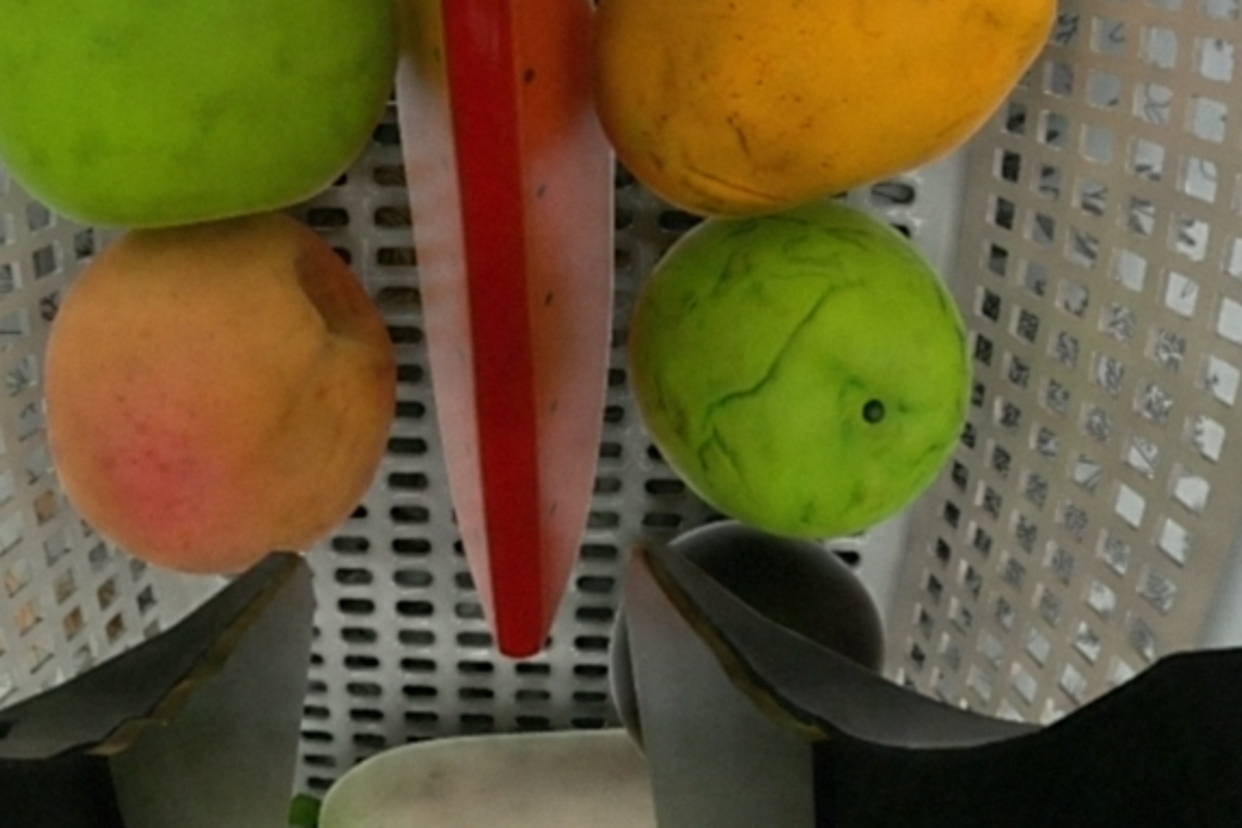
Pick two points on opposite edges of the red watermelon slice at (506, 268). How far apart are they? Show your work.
Real span ~ 4.1 cm
Endpoints: (420, 279), (612, 255)
Apparent span = sqrt((612 - 420)**2 + (279 - 255)**2) = 193 px
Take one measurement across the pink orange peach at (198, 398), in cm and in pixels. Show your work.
Real span ~ 6.9 cm
Endpoints: (45, 420), (396, 371)
Apparent span = sqrt((396 - 45)**2 + (420 - 371)**2) = 354 px
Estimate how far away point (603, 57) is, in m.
0.168
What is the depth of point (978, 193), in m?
0.209
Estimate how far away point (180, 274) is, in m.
0.180
